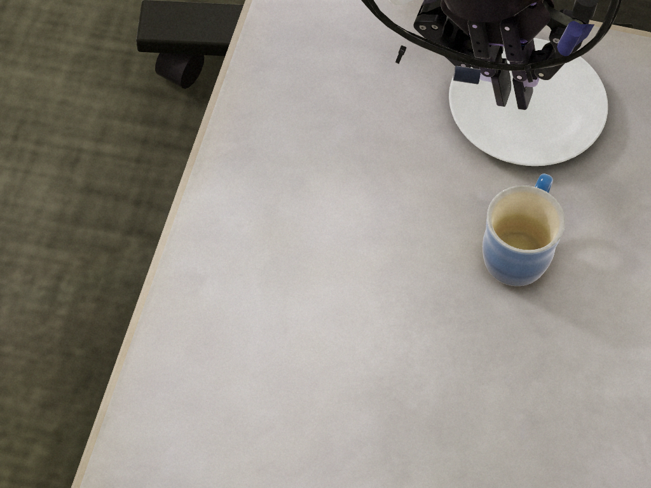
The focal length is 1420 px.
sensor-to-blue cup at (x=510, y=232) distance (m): 1.19
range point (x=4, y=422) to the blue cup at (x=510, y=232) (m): 0.68
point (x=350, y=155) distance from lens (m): 1.24
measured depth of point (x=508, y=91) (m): 1.13
